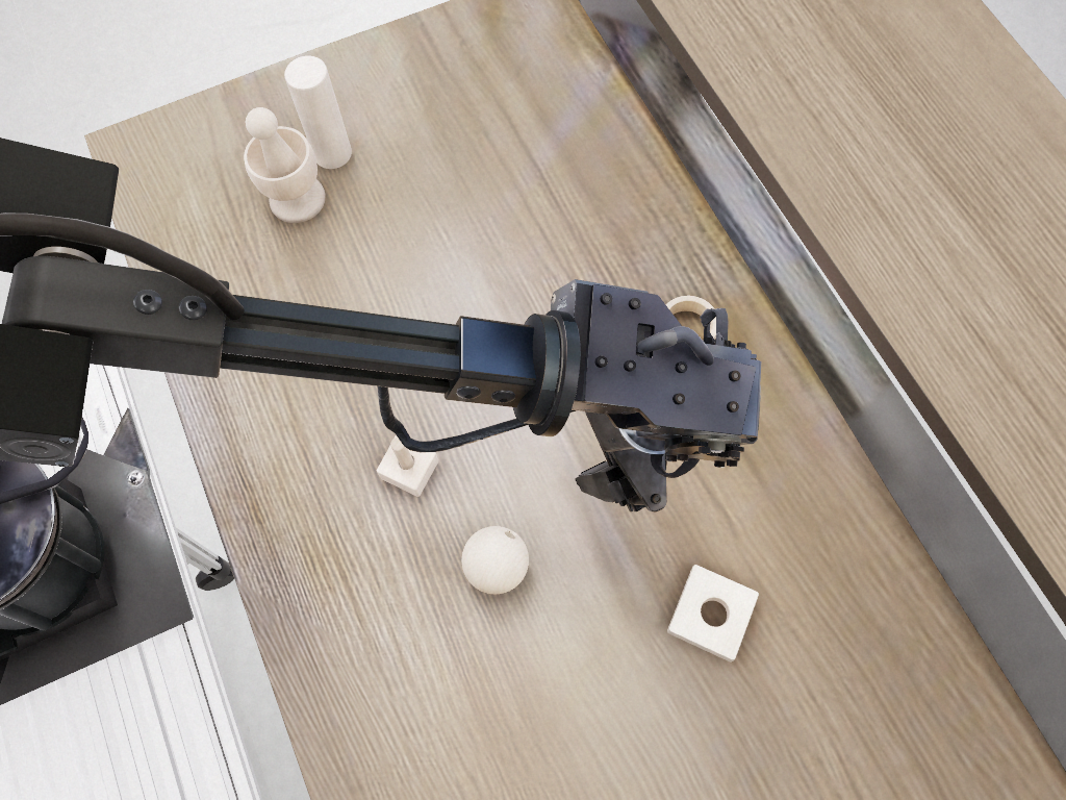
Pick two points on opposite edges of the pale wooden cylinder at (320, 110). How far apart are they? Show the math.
Physical size ≈ 2.8 cm
Opposite edges: (300, 118), (338, 105)
Size in the image = √((338 − 300)² + (118 − 105)²) = 40 px
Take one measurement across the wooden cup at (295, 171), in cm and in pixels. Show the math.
Physical size ≈ 4.4 cm
Opposite edges: (258, 188), (316, 163)
Size in the image = √((316 − 258)² + (188 − 163)²) = 63 px
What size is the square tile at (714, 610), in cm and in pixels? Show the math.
Physical size ≈ 4.5 cm
Opposite edges: (698, 647), (728, 579)
Size in the image = √((728 − 698)² + (647 − 579)²) = 74 px
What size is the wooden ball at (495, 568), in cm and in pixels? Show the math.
Physical size ≈ 4.0 cm
Opposite edges: (495, 526), (495, 593)
Size in the image = 593 − 526 = 67 px
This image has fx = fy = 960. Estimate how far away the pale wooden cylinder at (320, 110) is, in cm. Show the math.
Depth = focal length × physical size ÷ size in the image = 960 × 2.8 ÷ 40 = 67.2 cm
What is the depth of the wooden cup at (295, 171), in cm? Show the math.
Depth = focal length × physical size ÷ size in the image = 960 × 4.4 ÷ 63 = 67.0 cm
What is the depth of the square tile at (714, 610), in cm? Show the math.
Depth = focal length × physical size ÷ size in the image = 960 × 4.5 ÷ 74 = 58.4 cm
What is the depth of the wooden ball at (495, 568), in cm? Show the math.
Depth = focal length × physical size ÷ size in the image = 960 × 4.0 ÷ 67 = 57.3 cm
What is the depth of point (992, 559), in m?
0.60
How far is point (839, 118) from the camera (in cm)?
56.3
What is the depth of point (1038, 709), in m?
0.56
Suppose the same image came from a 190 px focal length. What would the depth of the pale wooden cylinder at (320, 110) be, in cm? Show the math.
Depth = focal length × physical size ÷ size in the image = 190 × 2.8 ÷ 40 = 13.3 cm
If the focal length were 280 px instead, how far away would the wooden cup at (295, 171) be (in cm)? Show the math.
Depth = focal length × physical size ÷ size in the image = 280 × 4.4 ÷ 63 = 19.6 cm
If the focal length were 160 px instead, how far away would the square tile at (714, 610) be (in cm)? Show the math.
Depth = focal length × physical size ÷ size in the image = 160 × 4.5 ÷ 74 = 9.7 cm
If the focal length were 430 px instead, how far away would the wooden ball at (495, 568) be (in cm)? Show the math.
Depth = focal length × physical size ÷ size in the image = 430 × 4.0 ÷ 67 = 25.7 cm
